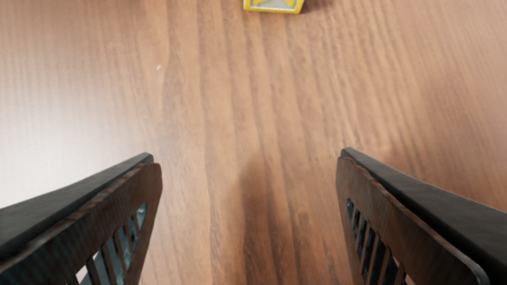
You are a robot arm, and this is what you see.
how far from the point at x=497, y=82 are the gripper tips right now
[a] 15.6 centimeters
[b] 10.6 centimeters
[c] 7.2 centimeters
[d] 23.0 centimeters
[a] 15.6 centimeters
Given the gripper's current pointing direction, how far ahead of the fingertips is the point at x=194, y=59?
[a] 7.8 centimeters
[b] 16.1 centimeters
[a] 7.8 centimeters
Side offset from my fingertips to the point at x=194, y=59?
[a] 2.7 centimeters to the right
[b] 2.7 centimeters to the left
[b] 2.7 centimeters to the left
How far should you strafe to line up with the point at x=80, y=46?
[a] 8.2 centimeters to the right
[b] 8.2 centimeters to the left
[b] 8.2 centimeters to the left
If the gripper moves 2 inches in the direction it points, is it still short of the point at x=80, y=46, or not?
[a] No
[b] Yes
[b] Yes
